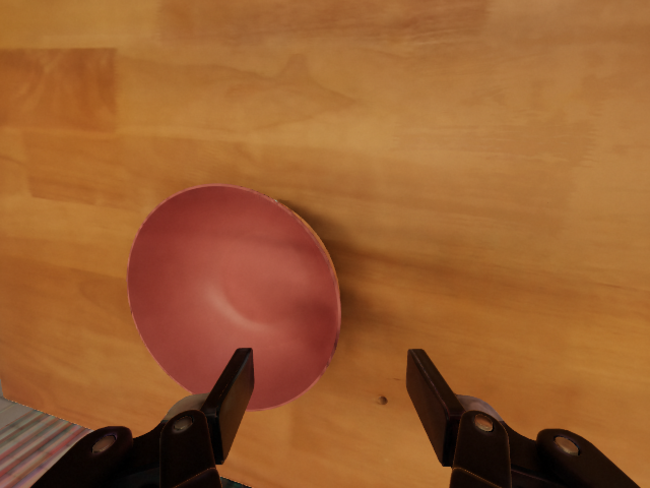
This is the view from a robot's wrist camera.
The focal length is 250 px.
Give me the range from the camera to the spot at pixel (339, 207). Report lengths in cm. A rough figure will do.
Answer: 21 centimetres
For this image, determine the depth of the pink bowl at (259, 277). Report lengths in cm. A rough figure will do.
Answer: 24 centimetres
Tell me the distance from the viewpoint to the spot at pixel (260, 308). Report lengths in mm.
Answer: 244 millimetres
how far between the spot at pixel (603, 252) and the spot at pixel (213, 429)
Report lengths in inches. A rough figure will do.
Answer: 10 inches
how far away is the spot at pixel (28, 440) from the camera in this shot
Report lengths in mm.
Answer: 529 millimetres
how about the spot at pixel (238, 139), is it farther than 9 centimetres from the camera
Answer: Yes
